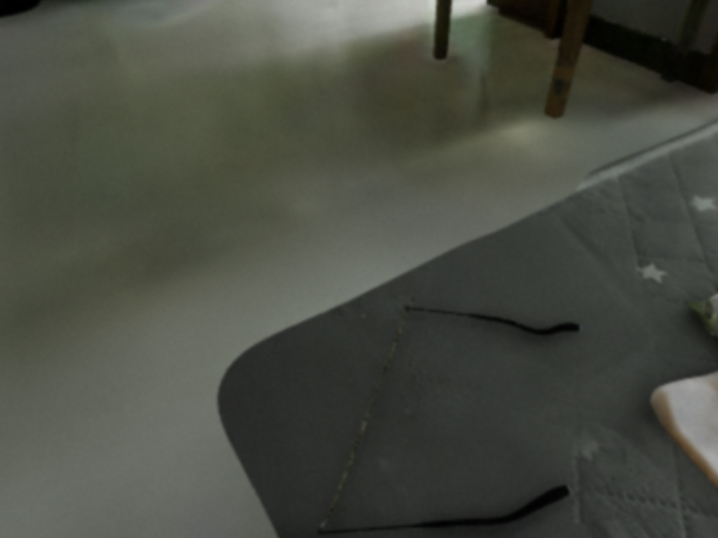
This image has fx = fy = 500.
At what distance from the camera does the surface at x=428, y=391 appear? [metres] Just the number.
0.308
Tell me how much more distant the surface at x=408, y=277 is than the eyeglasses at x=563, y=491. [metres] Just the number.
0.167
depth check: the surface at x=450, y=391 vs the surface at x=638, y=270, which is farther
surface at x=638, y=270
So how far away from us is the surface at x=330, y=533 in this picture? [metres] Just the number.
0.250
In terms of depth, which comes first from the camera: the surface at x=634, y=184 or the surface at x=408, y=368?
surface at x=408, y=368
